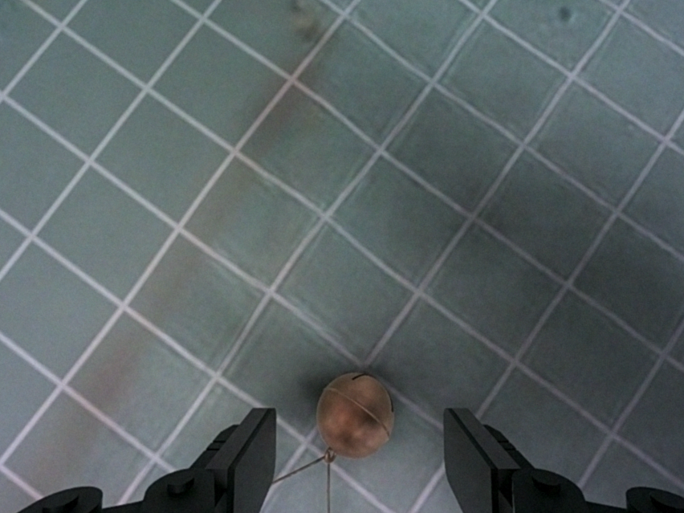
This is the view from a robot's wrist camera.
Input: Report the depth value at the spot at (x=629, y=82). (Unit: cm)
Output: 13.8 centimetres
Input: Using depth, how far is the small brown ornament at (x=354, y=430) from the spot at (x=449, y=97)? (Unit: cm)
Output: 13.3 centimetres
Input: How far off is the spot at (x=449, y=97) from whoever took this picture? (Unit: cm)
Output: 14.0 centimetres
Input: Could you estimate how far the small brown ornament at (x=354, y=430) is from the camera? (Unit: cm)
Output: 10.9 centimetres
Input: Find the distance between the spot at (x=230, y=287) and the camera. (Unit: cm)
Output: 13.9 centimetres
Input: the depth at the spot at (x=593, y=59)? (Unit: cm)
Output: 13.8 centimetres
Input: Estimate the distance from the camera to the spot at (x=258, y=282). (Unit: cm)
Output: 13.9 centimetres
